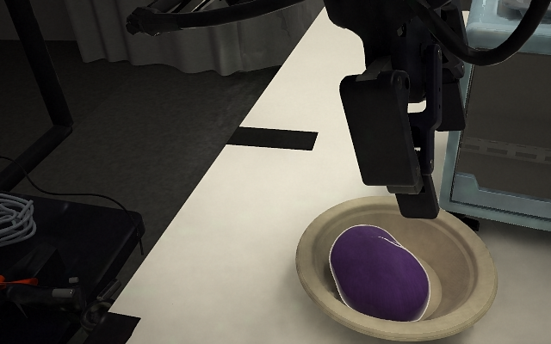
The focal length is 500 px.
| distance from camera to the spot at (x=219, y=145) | 2.155 m. |
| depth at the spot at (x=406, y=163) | 0.238 m. |
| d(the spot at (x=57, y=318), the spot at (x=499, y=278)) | 0.411 m. |
